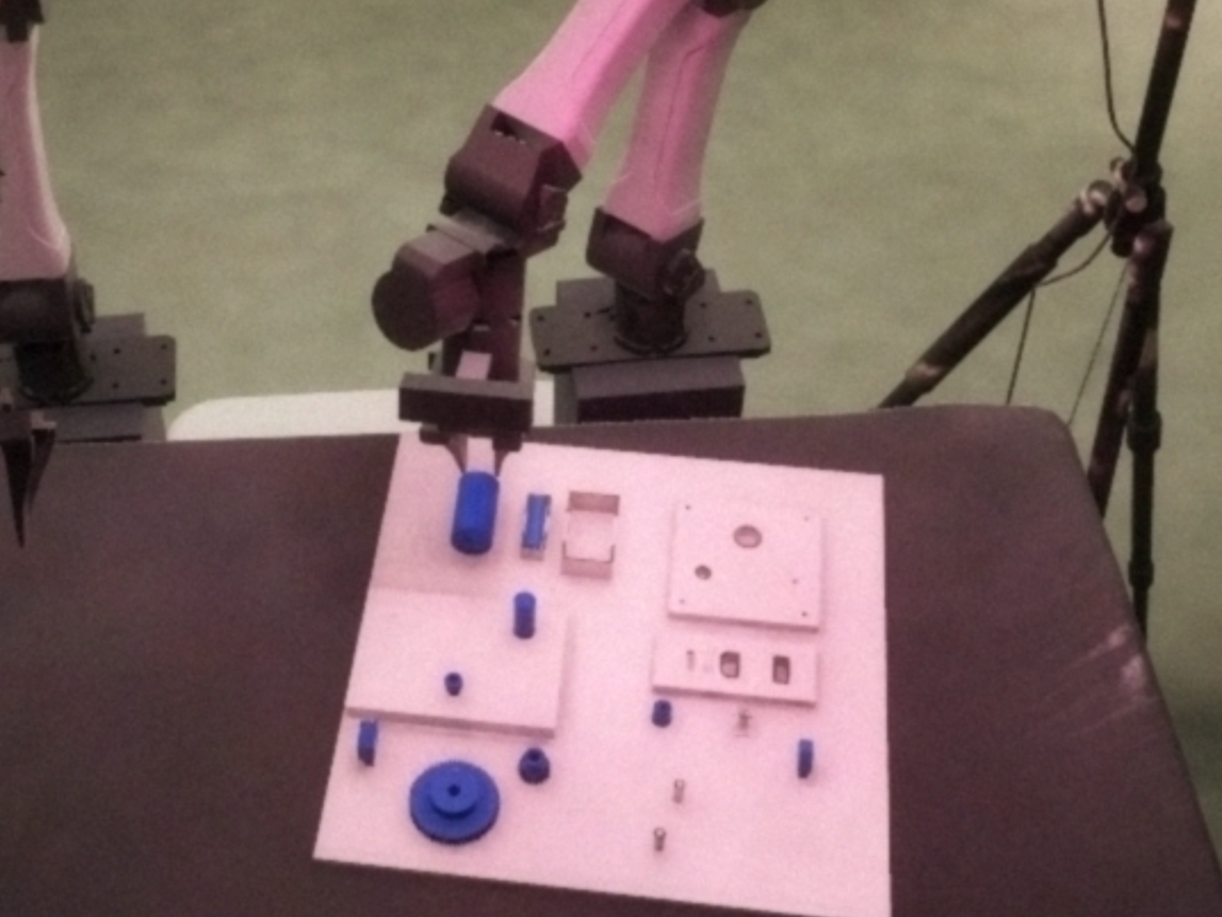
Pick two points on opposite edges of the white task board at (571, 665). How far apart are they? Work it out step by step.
Physical size: about 38.2 cm
Opposite edges: (358, 640), (886, 702)
Size in pixels = sqrt((886 - 358)^2 + (702 - 640)^2) = 532 px
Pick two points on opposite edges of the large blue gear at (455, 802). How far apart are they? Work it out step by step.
Physical size: about 6.2 cm
Opposite edges: (408, 802), (499, 802)
Size in pixels = 499 - 408 = 91 px
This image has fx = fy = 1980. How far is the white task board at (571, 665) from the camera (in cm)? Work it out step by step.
Distance = focal length * physical size / size in pixels = 1980 * 38.2 / 532 = 142.2 cm
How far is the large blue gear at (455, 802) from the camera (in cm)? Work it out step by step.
Distance = focal length * physical size / size in pixels = 1980 * 6.2 / 91 = 134.9 cm
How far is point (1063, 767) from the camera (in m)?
1.38
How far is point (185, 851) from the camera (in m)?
1.35
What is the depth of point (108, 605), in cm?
149.6
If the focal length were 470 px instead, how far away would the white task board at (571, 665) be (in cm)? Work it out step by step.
Distance = focal length * physical size / size in pixels = 470 * 38.2 / 532 = 33.7 cm
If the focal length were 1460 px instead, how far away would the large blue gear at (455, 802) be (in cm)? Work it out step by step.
Distance = focal length * physical size / size in pixels = 1460 * 6.2 / 91 = 99.5 cm
